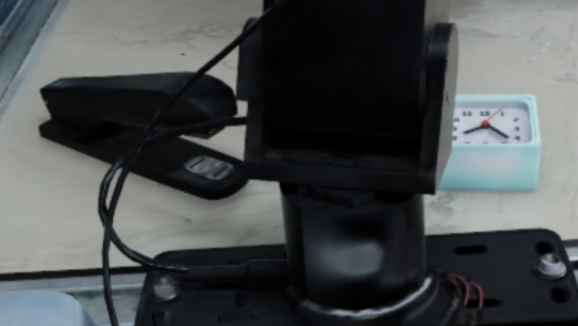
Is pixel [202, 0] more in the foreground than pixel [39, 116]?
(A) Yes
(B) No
B
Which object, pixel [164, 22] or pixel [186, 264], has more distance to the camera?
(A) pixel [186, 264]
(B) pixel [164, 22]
B
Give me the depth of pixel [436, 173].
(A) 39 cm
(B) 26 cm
A
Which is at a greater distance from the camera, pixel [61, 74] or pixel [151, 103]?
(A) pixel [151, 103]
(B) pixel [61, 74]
B
